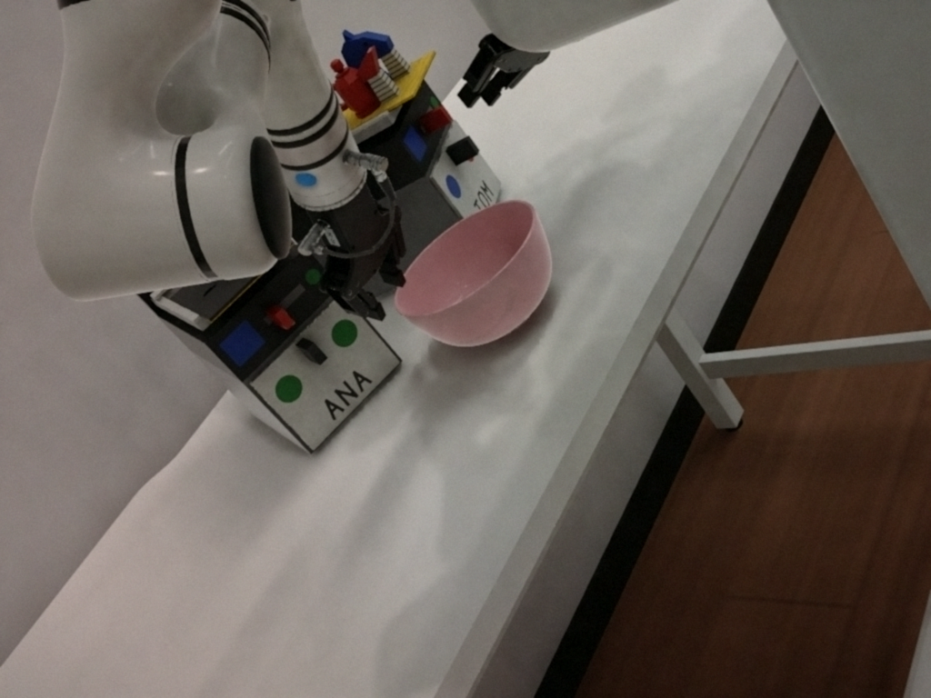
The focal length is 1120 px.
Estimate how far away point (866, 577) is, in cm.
151.1
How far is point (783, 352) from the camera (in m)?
1.70
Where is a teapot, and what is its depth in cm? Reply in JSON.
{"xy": [361, 102], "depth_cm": 109.1}
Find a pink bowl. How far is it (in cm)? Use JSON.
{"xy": [488, 301], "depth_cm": 92.2}
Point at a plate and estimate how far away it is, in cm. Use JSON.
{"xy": [418, 74], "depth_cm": 110.2}
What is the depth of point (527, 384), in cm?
90.9
